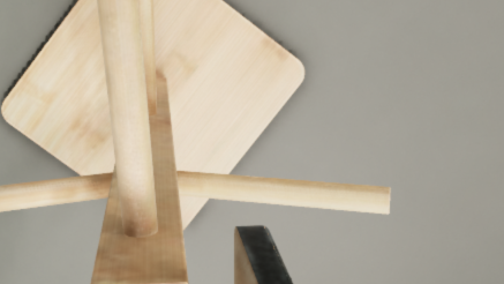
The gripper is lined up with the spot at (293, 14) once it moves 115 mm right and 25 mm up.
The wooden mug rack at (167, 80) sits 332 mm from the gripper's fingertips.
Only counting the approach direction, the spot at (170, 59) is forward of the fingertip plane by 331 mm.
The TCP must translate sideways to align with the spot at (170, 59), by 27 mm right.
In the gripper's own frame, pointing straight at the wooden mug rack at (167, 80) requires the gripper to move down.
